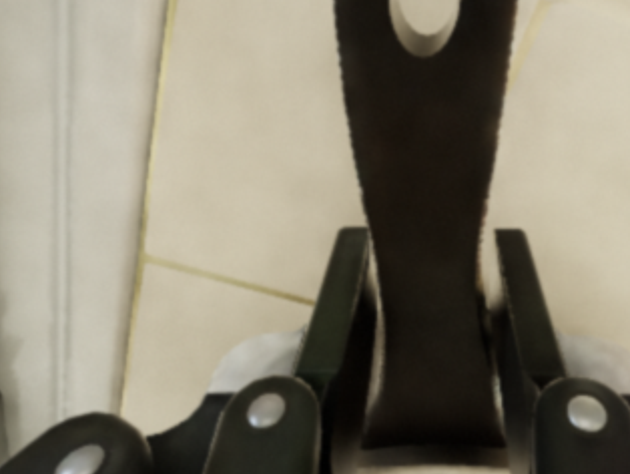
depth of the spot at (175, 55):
126 mm
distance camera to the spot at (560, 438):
57 mm
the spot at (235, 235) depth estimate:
156 mm
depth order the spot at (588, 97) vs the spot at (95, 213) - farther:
The spot at (95, 213)
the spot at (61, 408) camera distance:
234 mm
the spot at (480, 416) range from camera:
101 mm
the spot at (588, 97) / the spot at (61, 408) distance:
218 mm
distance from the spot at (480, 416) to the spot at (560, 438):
46 mm
